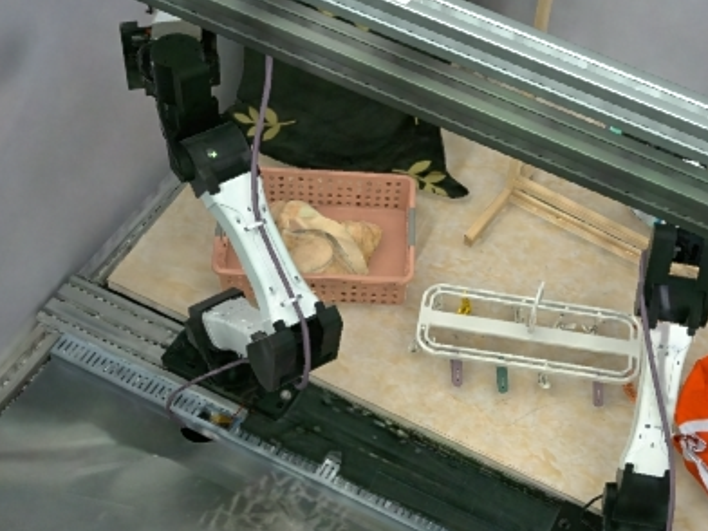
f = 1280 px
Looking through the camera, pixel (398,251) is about 6.6 ft away.
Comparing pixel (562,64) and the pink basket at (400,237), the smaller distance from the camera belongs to pixel (562,64).
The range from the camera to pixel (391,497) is 5.7 ft.
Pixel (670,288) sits 5.2 ft from the camera.
